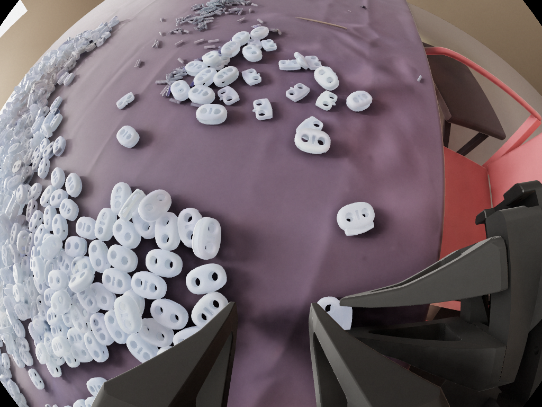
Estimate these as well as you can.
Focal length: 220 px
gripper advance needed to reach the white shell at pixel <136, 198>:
3.9 cm
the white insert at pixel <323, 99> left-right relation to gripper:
Right
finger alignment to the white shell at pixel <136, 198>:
8.9 cm to the left; 4.7 cm up
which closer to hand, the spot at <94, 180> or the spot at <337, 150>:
The spot at <337, 150>
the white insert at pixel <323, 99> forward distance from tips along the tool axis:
8.4 cm
